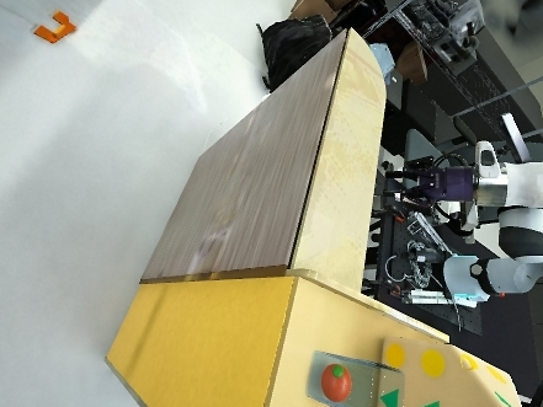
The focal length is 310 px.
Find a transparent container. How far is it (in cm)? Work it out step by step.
Position in the image: (376, 381)
Endpoints: (306, 380), (403, 400)
Apparent size = sqrt((403 - 306)^2 + (400 - 380)^2) = 99 px
Actual size: about 11.9 cm
Depth = focal length * actual size / apparent size = 310 * 11.9 / 99 = 37.3 cm
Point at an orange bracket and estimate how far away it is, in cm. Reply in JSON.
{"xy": [49, 35], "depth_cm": 125.8}
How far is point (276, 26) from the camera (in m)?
1.90
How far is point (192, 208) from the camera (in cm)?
111.4
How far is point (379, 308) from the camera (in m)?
0.50
